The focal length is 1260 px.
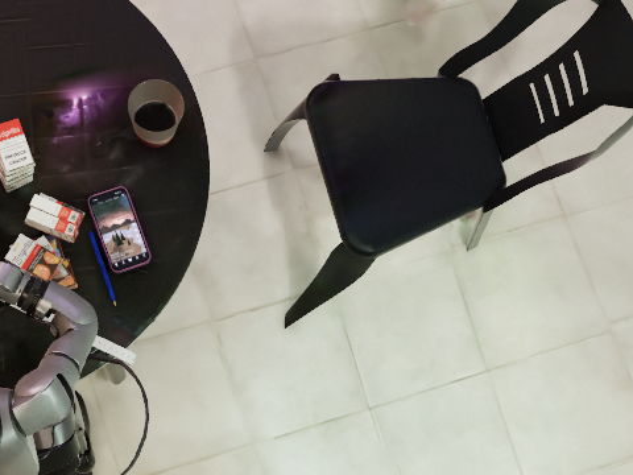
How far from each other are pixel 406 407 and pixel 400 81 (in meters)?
0.835

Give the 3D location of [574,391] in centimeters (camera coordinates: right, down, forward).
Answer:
(65.7, 39.2, 322.9)

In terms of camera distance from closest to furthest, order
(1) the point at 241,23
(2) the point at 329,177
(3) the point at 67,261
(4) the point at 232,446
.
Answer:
(3) the point at 67,261 < (2) the point at 329,177 < (4) the point at 232,446 < (1) the point at 241,23

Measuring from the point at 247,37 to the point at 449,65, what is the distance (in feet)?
2.316

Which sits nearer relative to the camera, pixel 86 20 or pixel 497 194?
pixel 86 20

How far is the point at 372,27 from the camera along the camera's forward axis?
341.0 cm

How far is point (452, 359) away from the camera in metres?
3.209

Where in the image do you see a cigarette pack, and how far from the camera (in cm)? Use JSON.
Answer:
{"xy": [20, 152], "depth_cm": 230.2}

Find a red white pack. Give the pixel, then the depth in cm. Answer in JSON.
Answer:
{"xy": [53, 228], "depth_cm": 229.3}

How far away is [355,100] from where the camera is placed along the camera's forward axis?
2846mm

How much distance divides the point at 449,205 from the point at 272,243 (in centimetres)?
58.2

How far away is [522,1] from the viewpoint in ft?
8.592

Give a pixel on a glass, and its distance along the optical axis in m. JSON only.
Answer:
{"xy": [154, 124], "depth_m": 2.423}

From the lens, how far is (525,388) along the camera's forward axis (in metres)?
3.214

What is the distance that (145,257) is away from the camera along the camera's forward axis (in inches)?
94.30

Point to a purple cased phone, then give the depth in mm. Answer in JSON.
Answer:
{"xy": [129, 250], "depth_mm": 2394}

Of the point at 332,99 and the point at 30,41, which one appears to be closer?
the point at 30,41

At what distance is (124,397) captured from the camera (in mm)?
3079

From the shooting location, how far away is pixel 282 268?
3.211 metres

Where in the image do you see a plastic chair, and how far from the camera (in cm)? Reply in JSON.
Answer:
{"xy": [397, 194], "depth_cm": 281.8}

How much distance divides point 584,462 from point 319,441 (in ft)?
2.210

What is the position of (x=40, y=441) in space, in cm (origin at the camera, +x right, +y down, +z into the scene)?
(-51.6, 38.1, 234.3)
